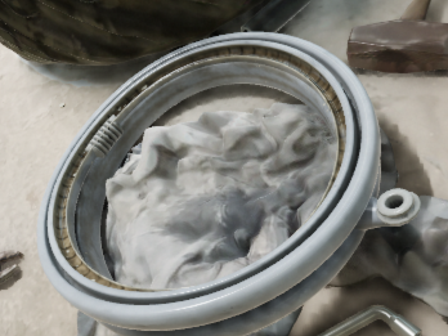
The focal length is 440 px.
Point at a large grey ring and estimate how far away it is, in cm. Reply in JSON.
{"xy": [305, 77], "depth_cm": 42.0}
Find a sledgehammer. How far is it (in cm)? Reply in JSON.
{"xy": [401, 49], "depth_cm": 42.9}
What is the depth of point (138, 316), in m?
0.31
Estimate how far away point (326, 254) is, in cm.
29.4
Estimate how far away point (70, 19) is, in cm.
56.7
